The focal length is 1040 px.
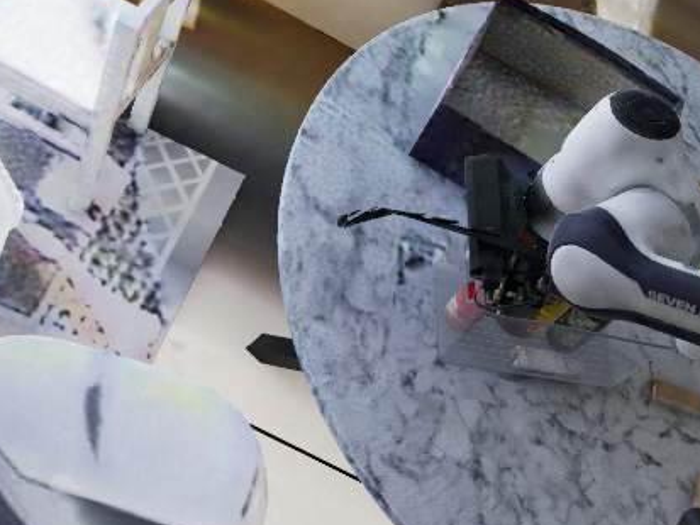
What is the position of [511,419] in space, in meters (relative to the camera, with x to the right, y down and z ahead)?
(0.191, 0.186, 1.226)

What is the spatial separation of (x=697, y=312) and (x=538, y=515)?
42.8 centimetres

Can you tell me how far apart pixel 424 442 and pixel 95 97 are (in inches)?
38.03

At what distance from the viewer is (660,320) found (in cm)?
86.4

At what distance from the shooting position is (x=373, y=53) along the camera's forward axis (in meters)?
1.46

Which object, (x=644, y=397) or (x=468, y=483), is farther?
(x=644, y=397)

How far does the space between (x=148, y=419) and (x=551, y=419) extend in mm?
522

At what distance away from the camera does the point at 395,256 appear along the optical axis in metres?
1.29

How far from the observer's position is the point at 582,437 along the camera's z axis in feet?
4.09

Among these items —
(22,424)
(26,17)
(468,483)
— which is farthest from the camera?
(26,17)

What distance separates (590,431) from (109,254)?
1.08m

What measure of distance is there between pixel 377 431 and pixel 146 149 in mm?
1163

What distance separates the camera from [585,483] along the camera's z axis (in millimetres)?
1216

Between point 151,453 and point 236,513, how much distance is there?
0.13 m

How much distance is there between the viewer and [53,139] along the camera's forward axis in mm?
1890

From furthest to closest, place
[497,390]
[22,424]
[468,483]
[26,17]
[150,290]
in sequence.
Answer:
1. [150,290]
2. [26,17]
3. [22,424]
4. [497,390]
5. [468,483]

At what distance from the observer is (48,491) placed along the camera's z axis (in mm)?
1302

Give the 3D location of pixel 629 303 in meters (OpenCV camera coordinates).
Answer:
(0.240, 0.036, 0.878)

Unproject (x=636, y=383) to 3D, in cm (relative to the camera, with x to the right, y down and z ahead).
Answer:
(36.9, 15.6, 131.9)

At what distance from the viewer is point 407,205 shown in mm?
1336

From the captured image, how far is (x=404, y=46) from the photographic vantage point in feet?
4.87

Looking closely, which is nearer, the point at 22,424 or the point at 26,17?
the point at 22,424

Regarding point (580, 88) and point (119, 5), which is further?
point (119, 5)
